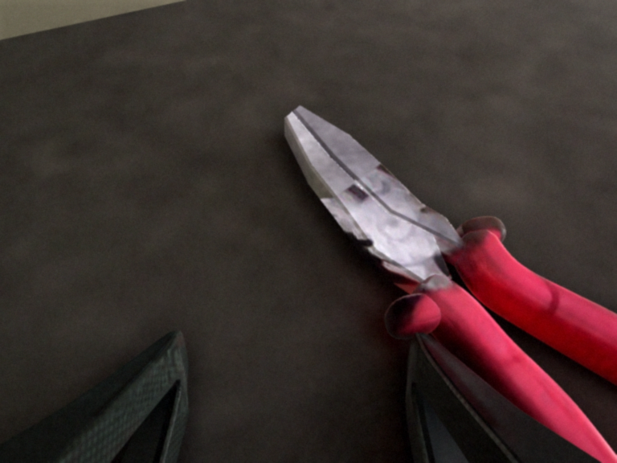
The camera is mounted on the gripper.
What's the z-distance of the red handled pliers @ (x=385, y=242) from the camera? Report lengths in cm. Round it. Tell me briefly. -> The z-distance from the camera to the red handled pliers @ (x=385, y=242) is 11 centimetres.
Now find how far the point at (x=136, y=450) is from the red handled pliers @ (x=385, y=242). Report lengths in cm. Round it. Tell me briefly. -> Straight-line distance, the red handled pliers @ (x=385, y=242) to the point at (x=136, y=450): 8 centimetres.
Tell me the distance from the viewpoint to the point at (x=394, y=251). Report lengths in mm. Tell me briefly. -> Looking through the camera, the point at (x=394, y=251) is about 105 millimetres away.
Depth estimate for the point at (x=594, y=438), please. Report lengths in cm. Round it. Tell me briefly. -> The point at (x=594, y=438) lies at roughly 8 centimetres from the camera.
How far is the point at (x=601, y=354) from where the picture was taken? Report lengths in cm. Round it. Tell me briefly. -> Along the camera's viewing axis, the point at (x=601, y=354) is 9 centimetres out.
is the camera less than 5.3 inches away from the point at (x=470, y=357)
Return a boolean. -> true
